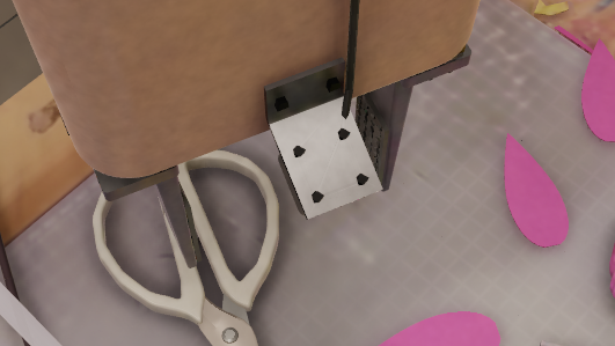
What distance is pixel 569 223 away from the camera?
0.486 meters

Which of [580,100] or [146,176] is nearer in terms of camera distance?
[146,176]

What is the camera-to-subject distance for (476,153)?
50.5 cm

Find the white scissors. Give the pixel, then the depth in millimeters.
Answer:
(235, 331), 442 millimeters

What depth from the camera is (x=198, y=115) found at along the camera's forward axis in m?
0.312

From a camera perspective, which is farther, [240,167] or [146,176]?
[240,167]

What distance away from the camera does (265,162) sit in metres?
0.498

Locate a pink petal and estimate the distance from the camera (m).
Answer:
(454, 344), 0.448 m

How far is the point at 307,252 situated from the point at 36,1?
0.807ft

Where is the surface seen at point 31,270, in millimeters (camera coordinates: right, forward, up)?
(-130, 464, -46)

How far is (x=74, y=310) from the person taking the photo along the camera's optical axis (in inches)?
17.89

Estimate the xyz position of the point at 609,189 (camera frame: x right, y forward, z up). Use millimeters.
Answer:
(148, 496, -8)

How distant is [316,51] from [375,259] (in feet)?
0.598

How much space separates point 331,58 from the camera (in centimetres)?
31.8

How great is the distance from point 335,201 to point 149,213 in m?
0.178

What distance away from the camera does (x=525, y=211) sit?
0.484 meters

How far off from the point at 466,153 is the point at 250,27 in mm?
240

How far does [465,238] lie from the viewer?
480 mm
